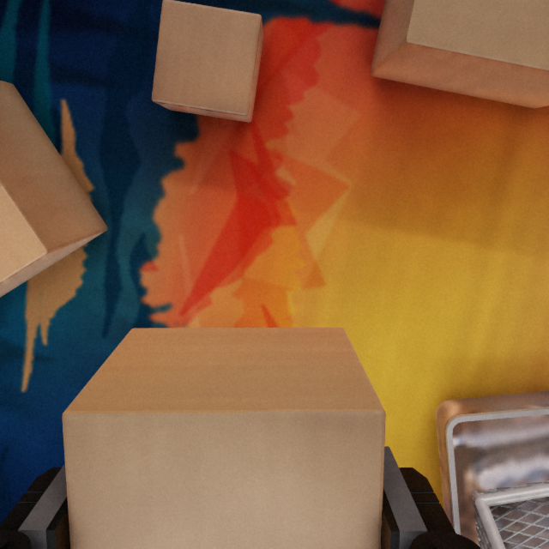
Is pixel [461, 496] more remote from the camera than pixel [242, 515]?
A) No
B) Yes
B) Yes
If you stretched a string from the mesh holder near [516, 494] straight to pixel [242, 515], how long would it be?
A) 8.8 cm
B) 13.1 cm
B) 13.1 cm
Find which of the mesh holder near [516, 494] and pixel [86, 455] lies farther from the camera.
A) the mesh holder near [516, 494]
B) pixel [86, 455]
A) the mesh holder near [516, 494]
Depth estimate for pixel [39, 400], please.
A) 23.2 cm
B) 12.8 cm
A) 23.2 cm
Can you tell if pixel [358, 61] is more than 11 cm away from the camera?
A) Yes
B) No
A) Yes
